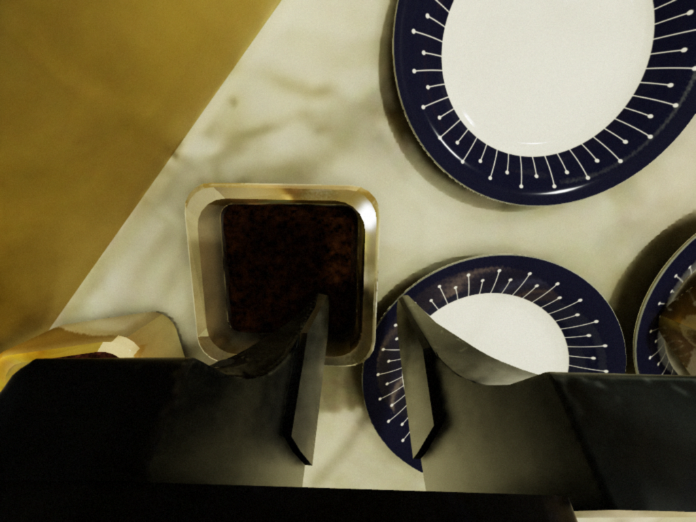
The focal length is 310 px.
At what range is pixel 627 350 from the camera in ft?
0.645

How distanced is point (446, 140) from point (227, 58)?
0.116 m

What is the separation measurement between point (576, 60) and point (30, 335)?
0.340m

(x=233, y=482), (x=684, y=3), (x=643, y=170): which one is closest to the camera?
(x=233, y=482)

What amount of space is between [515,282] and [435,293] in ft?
0.148

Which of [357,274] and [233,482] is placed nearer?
[233,482]

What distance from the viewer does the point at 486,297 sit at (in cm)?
18.4

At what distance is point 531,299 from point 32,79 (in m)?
0.229

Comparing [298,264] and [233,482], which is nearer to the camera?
[233,482]

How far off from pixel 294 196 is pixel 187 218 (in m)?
0.051

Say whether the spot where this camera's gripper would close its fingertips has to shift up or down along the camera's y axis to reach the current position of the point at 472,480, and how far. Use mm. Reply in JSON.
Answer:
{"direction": "down", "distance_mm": 28}

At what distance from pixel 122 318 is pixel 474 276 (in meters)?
0.207

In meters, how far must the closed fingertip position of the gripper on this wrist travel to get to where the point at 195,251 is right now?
0.081

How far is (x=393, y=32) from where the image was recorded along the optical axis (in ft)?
0.472

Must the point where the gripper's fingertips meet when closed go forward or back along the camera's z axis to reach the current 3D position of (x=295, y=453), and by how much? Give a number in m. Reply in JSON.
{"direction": "back", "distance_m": 0.050}

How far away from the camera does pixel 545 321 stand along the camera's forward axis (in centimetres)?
18.7

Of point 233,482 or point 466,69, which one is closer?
point 233,482

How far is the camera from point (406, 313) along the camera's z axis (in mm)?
117

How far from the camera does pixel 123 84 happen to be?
11.6 cm

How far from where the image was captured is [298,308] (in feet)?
0.542

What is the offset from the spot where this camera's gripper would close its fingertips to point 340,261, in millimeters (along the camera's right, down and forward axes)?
(-10, -15, 15)

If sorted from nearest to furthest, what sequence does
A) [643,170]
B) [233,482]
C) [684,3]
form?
[233,482] → [684,3] → [643,170]

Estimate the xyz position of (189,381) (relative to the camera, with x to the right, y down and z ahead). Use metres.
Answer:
(-0.018, 0.014, 0.036)

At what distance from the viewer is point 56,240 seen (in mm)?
147

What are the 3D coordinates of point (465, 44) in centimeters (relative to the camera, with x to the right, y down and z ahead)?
(5.9, -10.8, 15.7)

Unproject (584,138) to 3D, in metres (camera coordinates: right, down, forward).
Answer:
(0.123, -0.064, 0.163)

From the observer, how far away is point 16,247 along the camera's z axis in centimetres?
13.0
